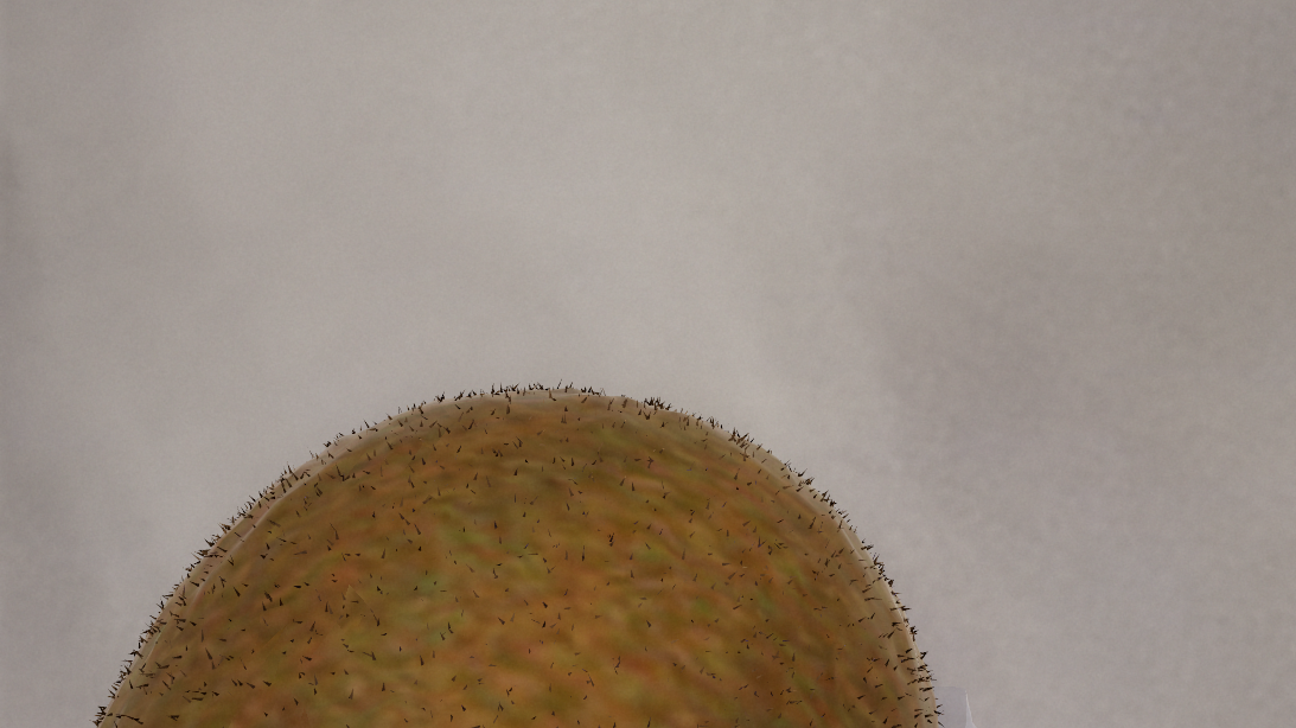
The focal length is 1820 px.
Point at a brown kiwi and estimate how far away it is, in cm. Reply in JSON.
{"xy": [518, 706], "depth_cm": 8.5}
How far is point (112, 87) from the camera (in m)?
0.187
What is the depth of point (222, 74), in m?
0.186
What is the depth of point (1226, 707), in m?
0.181
